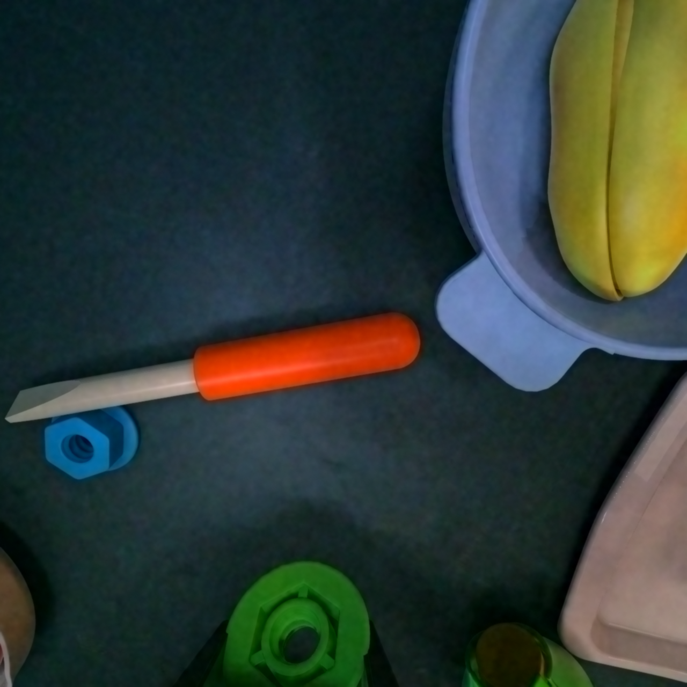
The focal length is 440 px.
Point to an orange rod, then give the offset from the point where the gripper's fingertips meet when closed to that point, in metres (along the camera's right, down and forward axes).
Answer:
[353,351], offset (0.014, -0.074, 0.034)

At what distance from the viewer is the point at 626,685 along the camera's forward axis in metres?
0.215

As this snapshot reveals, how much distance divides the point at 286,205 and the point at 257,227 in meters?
0.013

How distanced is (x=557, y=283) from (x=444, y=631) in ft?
0.568

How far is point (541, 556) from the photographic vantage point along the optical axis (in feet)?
0.634

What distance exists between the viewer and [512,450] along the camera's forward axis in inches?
7.00

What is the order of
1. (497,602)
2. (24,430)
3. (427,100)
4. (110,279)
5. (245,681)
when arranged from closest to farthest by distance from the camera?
(245,681), (427,100), (110,279), (24,430), (497,602)

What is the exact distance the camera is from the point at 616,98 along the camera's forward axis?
10.2 cm

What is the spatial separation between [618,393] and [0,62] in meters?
0.244

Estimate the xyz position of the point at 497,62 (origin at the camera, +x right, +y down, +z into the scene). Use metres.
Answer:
(0.043, -0.079, 0.123)

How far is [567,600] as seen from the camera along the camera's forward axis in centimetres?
18.7

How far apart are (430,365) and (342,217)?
64mm

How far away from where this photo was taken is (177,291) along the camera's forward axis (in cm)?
16.2

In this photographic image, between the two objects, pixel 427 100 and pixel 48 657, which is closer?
pixel 427 100

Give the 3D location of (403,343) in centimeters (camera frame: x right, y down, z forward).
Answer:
(2.0, 0.0, 14.5)

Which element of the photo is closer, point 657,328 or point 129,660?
point 657,328

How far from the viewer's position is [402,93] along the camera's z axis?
0.459 feet

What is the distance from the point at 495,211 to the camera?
13.5cm

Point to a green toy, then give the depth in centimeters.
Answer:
[297, 601], 10.9 centimeters
